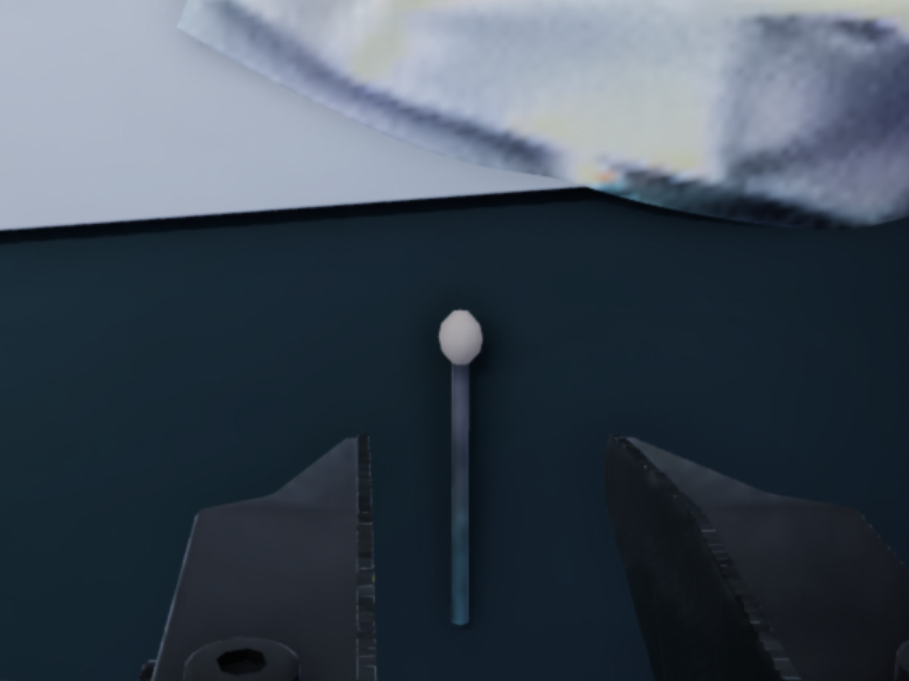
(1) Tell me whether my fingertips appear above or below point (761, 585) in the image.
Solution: In the image, the fingertips are above point (761, 585).
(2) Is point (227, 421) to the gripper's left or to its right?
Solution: Left, no doubt.
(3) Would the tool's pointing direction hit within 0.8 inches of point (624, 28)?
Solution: no
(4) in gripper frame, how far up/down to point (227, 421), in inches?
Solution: The gripper should go 0.5 inches down.
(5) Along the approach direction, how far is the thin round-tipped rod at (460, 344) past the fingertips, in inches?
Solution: Approx. 1.7 inches.
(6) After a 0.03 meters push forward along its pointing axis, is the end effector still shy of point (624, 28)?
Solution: yes
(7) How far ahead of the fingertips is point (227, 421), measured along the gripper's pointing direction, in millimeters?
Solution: Looks like 46 millimeters.
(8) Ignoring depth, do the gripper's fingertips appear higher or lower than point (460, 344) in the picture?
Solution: In the picture, the gripper's fingertips appear lower than point (460, 344).
